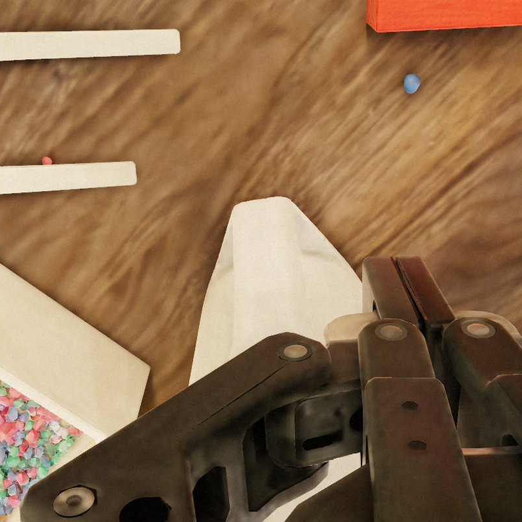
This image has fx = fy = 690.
(1) Tell me the gap between the fingertips and the spot at (195, 334). Answer in cm.
Solution: 17.2
(2) What left-right and up-down translation of the end effector aligns it with the spot at (430, 51), leaving depth alone (cm)?
Solution: right: 3.4, then up: 4.6
(3) aim check on the spot at (174, 248), tolerance 4 cm
Solution: Nope
(4) Give the along-axis distance from the fingertip plane to the spot at (430, 51). Answer in cm.
Solution: 12.7
